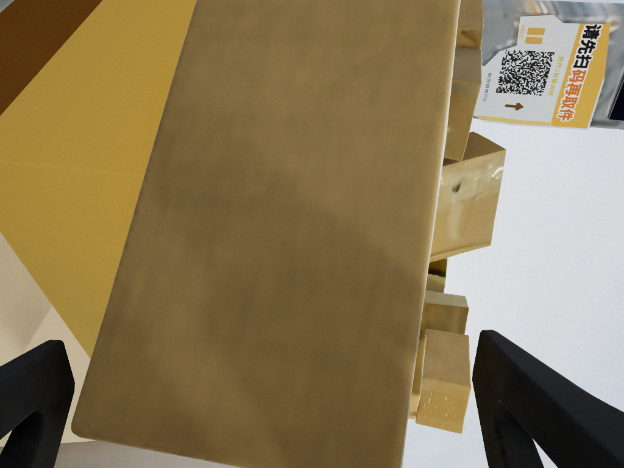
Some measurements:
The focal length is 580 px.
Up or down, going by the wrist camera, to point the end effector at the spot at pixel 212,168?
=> up
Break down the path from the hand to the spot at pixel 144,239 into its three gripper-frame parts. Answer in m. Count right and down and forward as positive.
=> (-0.026, -0.025, 0.008)
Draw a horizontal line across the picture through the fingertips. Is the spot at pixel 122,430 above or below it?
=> below
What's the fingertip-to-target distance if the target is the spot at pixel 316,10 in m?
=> 0.080
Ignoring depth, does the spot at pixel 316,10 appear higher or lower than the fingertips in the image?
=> higher
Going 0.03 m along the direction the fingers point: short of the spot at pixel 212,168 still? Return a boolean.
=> false
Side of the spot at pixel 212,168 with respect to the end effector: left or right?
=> left
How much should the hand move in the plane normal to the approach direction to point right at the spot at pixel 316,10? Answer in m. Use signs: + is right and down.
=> (0.010, -0.064)
